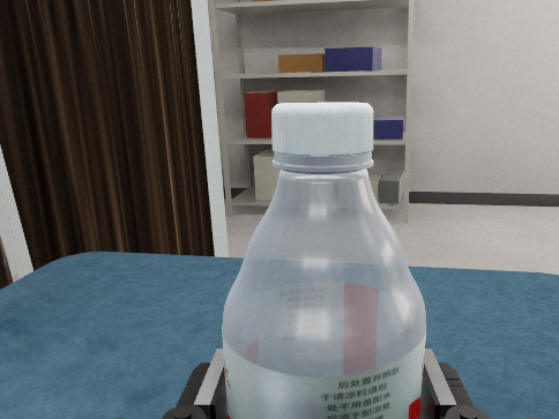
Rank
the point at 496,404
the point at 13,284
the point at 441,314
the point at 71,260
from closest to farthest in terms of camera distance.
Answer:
1. the point at 496,404
2. the point at 441,314
3. the point at 13,284
4. the point at 71,260

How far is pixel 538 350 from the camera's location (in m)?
0.435

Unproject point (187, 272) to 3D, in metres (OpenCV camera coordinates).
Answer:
(-0.121, 0.087, 0.663)

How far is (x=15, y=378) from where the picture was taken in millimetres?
455

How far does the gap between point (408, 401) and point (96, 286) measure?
0.562m

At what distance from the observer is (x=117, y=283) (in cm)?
64.4

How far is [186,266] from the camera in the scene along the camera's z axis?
2.252 feet

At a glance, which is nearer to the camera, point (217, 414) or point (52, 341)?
point (217, 414)

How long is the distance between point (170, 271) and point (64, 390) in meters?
0.251

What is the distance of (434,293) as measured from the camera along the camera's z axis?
21.99 inches

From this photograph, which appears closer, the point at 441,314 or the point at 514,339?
the point at 514,339

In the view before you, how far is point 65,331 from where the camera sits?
0.530 meters

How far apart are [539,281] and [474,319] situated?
14.0 centimetres

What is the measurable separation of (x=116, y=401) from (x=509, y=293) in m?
0.428

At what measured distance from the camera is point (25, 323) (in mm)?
554

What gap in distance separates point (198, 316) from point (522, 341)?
336 millimetres

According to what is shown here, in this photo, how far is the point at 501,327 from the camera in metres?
0.478

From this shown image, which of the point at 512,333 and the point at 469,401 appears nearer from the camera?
the point at 469,401

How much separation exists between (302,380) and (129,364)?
373mm

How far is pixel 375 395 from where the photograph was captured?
136 mm

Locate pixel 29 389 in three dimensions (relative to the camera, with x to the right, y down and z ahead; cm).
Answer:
(-21.3, 15.6, 43.7)

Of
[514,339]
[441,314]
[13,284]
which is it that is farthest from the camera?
[13,284]

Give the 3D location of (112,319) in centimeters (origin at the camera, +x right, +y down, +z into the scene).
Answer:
(-18.1, 12.2, 55.1)
